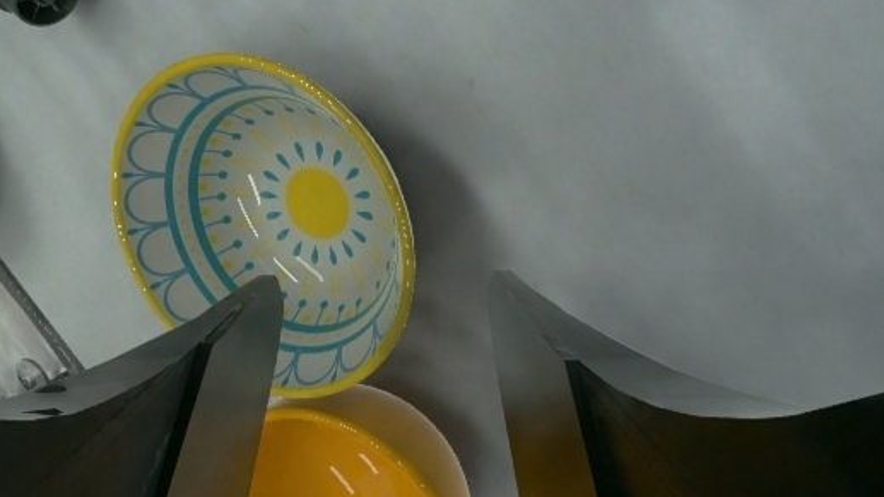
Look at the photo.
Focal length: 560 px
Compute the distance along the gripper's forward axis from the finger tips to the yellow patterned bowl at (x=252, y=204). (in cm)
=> 7.7 centimeters
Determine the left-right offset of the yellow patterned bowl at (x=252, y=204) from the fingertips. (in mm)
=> left: 54 millimeters
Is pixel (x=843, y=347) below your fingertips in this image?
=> yes
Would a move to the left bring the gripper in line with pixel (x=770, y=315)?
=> no
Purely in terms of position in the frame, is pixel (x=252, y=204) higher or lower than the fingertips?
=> higher
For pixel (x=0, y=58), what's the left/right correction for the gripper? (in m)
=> left: 0.198 meters
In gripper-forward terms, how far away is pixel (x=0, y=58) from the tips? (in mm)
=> 175 millimeters
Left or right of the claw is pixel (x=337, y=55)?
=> left
